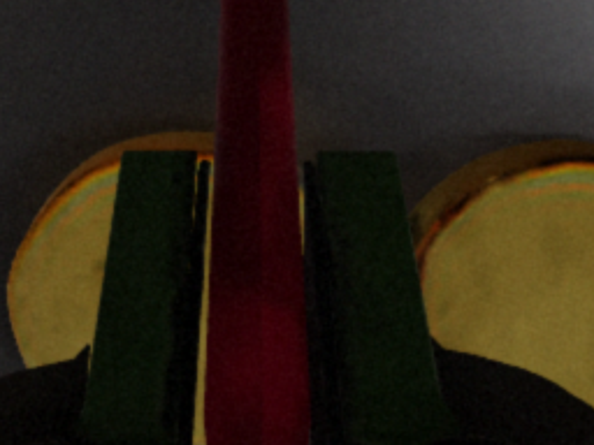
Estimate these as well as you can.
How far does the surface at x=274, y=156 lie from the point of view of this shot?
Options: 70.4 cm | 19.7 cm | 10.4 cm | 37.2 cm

10.4 cm

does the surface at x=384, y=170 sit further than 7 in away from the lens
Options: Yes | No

No

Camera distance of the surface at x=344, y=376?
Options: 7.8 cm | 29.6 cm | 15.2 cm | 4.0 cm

7.8 cm

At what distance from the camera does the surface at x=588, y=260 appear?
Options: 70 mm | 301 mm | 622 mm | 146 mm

301 mm

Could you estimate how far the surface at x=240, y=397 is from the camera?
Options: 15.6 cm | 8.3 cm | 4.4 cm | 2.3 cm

8.3 cm

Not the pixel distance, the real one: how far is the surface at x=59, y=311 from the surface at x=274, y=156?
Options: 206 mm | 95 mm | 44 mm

206 mm

